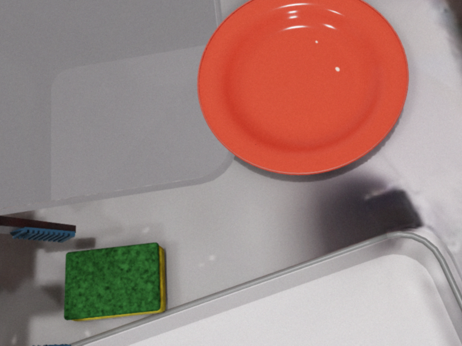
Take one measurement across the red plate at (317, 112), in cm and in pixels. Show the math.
Actual span ≈ 18.9 cm
Edge pixels: (197, 80), (408, 80)
Span in pixels = 408 − 197 = 211 px
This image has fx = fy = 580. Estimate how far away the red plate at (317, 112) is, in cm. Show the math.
Depth = focal length × actual span / span in pixels = 580 × 18.9 / 211 = 52.0 cm
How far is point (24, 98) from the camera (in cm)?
77.4
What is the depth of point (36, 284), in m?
0.51
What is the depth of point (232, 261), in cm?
49.5
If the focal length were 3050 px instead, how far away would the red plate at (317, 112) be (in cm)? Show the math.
Depth = focal length × actual span / span in pixels = 3050 × 18.9 / 211 = 273.2 cm
